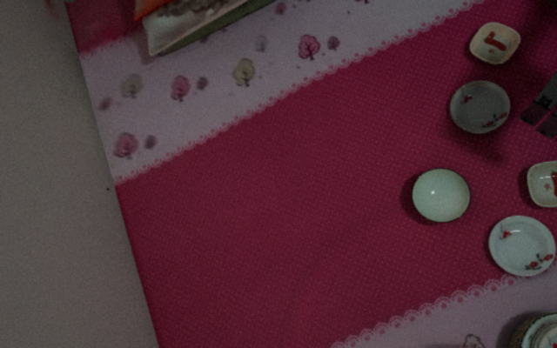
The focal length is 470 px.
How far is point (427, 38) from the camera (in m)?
1.277
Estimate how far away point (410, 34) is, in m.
1.295
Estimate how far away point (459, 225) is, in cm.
114.1
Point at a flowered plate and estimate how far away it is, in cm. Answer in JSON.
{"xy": [470, 110], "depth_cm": 119.0}
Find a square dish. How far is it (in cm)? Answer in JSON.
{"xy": [498, 35], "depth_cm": 120.5}
